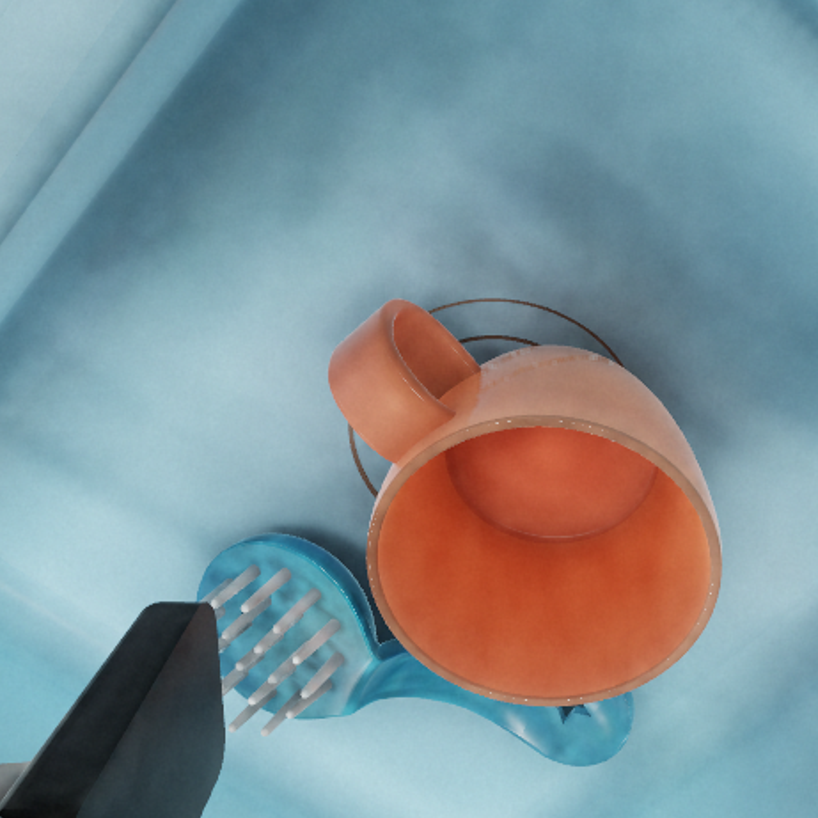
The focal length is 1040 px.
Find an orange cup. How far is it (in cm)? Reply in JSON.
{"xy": [520, 520], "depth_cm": 21.0}
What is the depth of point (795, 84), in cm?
17.2
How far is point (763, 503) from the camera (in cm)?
21.0
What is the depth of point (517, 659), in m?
0.187
